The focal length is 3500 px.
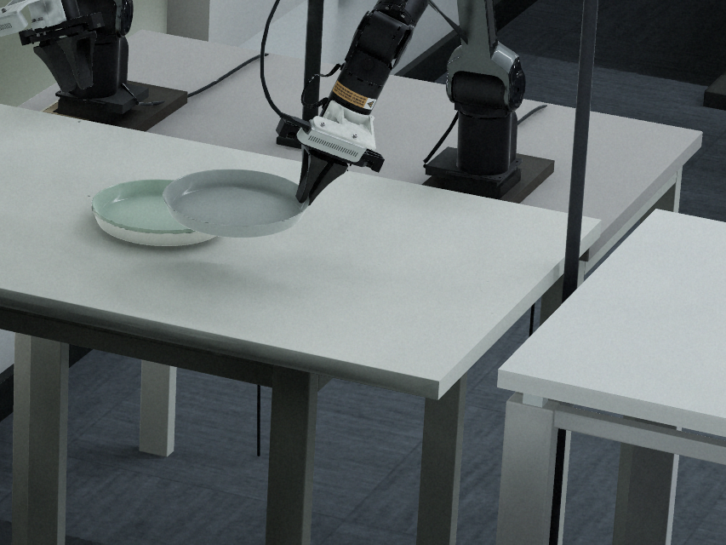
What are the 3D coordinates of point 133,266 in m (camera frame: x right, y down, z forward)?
(-0.291, -0.008, 4.432)

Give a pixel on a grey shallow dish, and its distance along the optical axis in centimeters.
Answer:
(208, 200), 444.1 centimeters

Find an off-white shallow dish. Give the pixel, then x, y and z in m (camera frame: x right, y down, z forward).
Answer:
(130,236), at (-0.298, -0.046, 4.490)

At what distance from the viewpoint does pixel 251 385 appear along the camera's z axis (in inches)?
232.66

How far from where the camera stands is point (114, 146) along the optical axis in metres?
4.830

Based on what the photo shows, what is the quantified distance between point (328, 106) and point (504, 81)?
0.425 meters

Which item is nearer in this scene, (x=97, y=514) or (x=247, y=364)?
(x=247, y=364)

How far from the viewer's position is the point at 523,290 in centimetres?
442.3

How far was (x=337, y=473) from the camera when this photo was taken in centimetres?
560.9

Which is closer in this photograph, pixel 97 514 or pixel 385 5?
pixel 385 5

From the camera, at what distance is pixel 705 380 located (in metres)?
4.182

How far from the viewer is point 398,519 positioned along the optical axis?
546.6 centimetres

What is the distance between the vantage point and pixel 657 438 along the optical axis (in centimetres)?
414.6

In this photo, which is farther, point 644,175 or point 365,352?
point 644,175

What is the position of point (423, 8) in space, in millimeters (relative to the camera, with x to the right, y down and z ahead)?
(76, -333, 4411)

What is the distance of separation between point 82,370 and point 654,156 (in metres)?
1.315

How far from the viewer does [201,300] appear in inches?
170.89

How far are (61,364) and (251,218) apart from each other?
72.9 cm

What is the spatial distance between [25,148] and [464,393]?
27.15 inches
